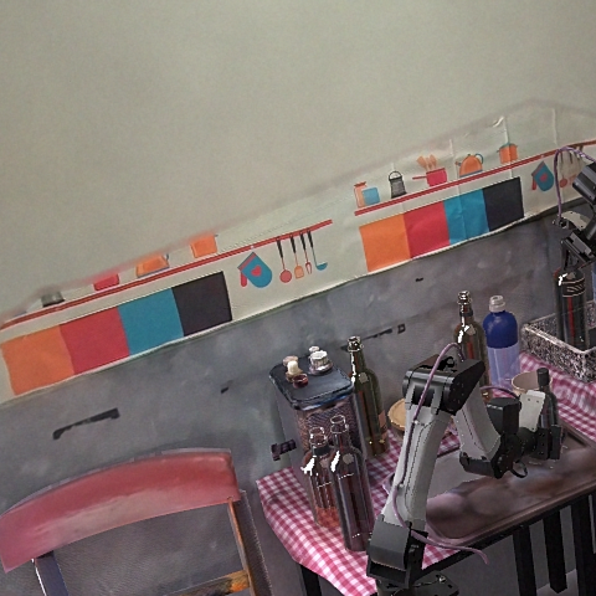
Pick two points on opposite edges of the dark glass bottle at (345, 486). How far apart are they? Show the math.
True size ≈ 6.5 cm
Opposite edges: (332, 489), (368, 482)
Apparent size = √((368 - 332)² + (489 - 482)²) = 37 px
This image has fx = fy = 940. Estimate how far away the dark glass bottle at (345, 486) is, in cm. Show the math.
Depth = focal length × true size / apparent size = 940 × 6.5 / 37 = 165.1 cm
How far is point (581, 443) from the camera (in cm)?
196.5
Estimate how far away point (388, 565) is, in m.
1.504
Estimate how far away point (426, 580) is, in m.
1.592
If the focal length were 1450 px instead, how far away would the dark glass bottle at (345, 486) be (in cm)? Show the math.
Depth = focal length × true size / apparent size = 1450 × 6.5 / 37 = 254.7 cm
